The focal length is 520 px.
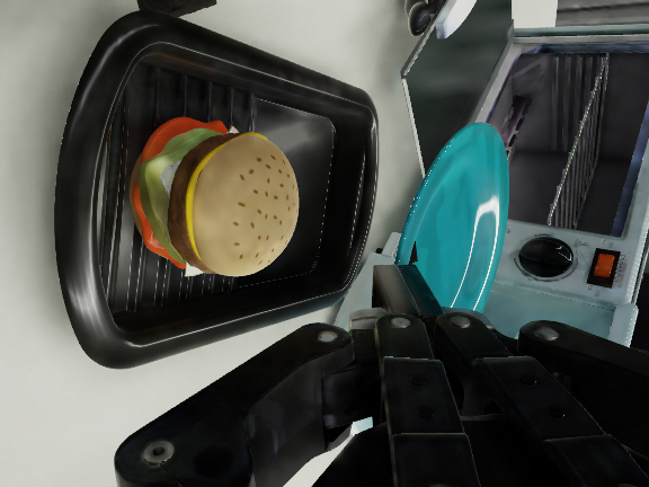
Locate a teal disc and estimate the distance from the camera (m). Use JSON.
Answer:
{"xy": [450, 229], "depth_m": 0.213}

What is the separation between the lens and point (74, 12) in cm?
20.2

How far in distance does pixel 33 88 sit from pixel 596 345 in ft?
0.675

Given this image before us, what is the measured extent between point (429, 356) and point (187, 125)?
178 millimetres

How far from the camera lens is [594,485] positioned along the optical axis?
0.245 ft

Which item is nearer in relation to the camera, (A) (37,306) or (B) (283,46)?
(A) (37,306)

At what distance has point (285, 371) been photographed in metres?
0.104

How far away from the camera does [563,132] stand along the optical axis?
0.645 metres

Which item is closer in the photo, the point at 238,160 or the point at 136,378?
the point at 238,160

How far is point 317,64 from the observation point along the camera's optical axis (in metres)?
0.352

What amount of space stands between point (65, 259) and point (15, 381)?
0.217ft

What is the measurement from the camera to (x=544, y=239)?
41.4 cm

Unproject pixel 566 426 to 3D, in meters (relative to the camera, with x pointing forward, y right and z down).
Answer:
(0.087, 0.039, 0.030)

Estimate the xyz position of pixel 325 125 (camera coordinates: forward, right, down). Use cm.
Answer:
(37.1, 0.0, -8.4)

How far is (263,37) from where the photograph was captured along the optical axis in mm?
300

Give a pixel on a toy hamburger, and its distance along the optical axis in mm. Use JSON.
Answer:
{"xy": [231, 186], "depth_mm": 214}

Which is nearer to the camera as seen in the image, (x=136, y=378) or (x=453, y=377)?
(x=453, y=377)

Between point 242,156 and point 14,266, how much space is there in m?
0.104

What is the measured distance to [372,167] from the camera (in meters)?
0.382
